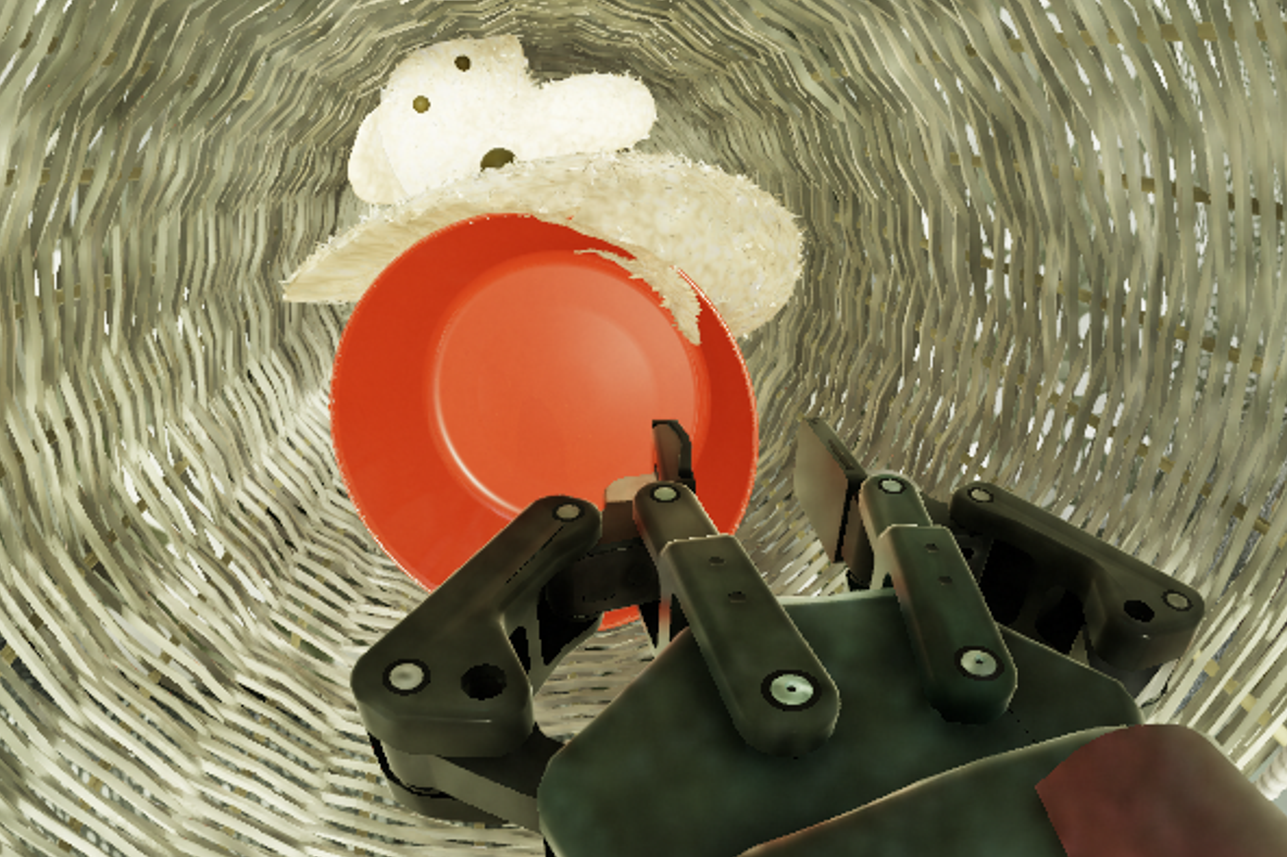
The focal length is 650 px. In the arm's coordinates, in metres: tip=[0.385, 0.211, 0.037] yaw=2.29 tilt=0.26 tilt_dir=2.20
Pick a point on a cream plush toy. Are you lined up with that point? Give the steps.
Cream plush toy: pixel (422, 155)
Going straight down, the gripper lands at: (681, 395)
Offset right in the picture ≈ -0.077 m
Offset up in the picture ≈ 0.076 m
Picture right, in the arm's axes = (cos(yaw), sin(yaw)) = (cos(2.29), sin(2.29)) = (-0.659, 0.752)
Picture up, in the arm's axes = (-sin(yaw), cos(yaw)) = (-0.752, -0.659)
Move = offset right * picture right + offset up * picture up = -0.077 * (-0.659, 0.752) + 0.076 * (-0.752, -0.659) = (-0.006, -0.108) m
Goal = tip + move = (0.385, 0.211) + (-0.006, -0.108) = (0.379, 0.103) m
Distance to move = sqrt((-0.006)^2 + (-0.108)^2) = 0.108 m
Lined up (within 0.02 m)? 0.108 >= 0.02, so no
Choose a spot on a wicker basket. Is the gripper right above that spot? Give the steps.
Wicker basket: pixel (279, 168)
Going straight down, the gripper lands at: (681, 395)
Offset right in the picture ≈ -0.124 m
Offset up in the picture ≈ 0.075 m
Picture right, in the arm's axes = (cos(yaw), sin(yaw)) = (cos(2.29), sin(2.29)) = (-0.659, 0.752)
Picture up, in the arm's axes = (-sin(yaw), cos(yaw)) = (-0.752, -0.659)
Move = offset right * picture right + offset up * picture up = -0.124 * (-0.659, 0.752) + 0.075 * (-0.752, -0.659) = (0.025, -0.143) m
Goal = tip + move = (0.385, 0.211) + (0.025, -0.143) = (0.410, 0.068) m
Distance to move = sqrt(0.025^2 + (-0.143)^2) = 0.145 m
Lined up (within 0.02 m)? 0.145 >= 0.02, so no
